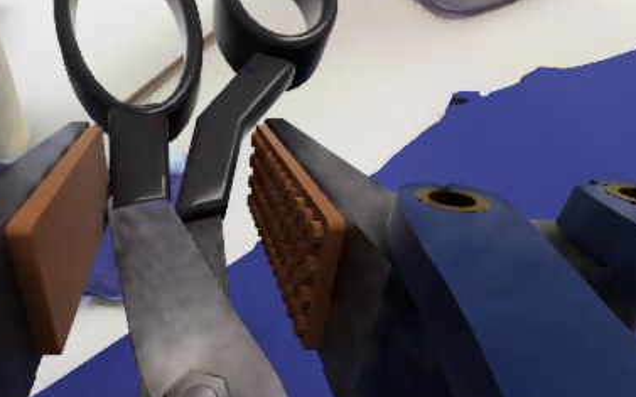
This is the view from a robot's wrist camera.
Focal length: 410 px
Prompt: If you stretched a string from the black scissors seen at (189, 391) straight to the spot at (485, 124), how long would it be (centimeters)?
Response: 33.3 cm.

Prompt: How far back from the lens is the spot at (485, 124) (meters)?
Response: 0.357 m.

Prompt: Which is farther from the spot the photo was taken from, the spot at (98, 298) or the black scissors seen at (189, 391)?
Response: The spot at (98, 298).

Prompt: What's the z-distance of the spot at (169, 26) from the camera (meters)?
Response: 0.390 m.

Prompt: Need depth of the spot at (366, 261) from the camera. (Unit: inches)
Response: 1.8 in.

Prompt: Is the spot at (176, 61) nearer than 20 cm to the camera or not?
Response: Nope.

